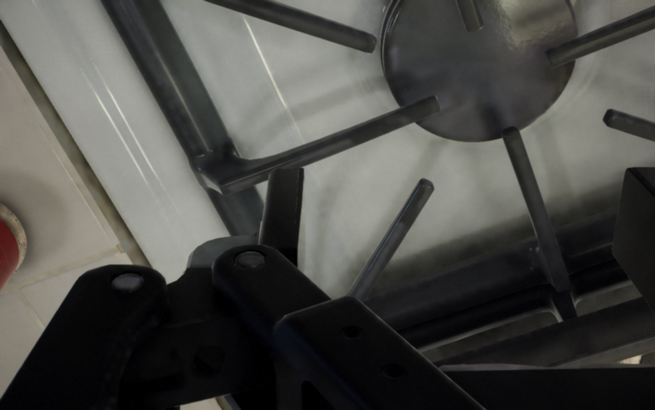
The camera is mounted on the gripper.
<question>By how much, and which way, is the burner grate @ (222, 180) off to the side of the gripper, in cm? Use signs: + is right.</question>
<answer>-7.1</answer>
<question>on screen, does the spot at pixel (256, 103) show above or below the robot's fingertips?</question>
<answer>above</answer>
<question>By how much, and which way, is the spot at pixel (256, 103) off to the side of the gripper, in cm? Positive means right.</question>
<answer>-6.0</answer>
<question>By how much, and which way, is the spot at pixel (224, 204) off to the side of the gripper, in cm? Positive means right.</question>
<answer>-7.4</answer>
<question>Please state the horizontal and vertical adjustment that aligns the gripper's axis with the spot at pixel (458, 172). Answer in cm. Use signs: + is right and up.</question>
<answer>+3.8, -8.0</answer>
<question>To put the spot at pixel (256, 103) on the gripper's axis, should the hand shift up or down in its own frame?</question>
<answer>down</answer>
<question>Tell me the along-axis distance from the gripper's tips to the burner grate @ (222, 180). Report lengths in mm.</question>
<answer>135</answer>
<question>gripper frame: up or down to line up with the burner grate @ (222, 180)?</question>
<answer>down</answer>
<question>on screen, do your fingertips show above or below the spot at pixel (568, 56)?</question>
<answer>below</answer>
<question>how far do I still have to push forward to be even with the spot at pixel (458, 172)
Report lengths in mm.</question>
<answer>193</answer>
